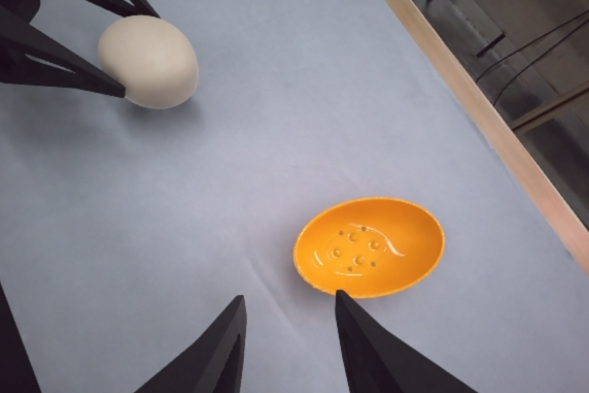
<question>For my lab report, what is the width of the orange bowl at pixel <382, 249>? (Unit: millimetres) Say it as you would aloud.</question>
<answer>seventy-eight millimetres</answer>
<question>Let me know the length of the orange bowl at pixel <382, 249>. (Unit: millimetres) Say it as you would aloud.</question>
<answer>one hundred twenty-six millimetres</answer>
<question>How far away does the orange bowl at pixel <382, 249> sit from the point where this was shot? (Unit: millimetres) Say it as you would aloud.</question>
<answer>two hundred thirty-two millimetres</answer>
